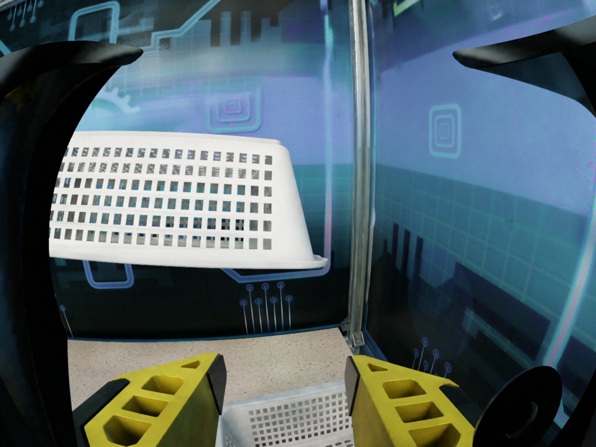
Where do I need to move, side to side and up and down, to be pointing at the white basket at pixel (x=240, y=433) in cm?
8.0 left, 33.8 down

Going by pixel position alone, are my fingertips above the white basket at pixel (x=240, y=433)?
Yes.

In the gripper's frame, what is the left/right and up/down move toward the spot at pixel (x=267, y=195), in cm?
3.5 left, 2.9 down

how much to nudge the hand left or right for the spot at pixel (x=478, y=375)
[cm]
24.9 right

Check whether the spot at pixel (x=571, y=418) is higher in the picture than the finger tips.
No.

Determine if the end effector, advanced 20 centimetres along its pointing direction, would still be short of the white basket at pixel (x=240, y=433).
No.

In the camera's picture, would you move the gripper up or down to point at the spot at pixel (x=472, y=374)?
down

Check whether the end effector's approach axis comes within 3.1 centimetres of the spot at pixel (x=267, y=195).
No.

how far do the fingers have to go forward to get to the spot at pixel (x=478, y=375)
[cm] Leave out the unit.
14.8

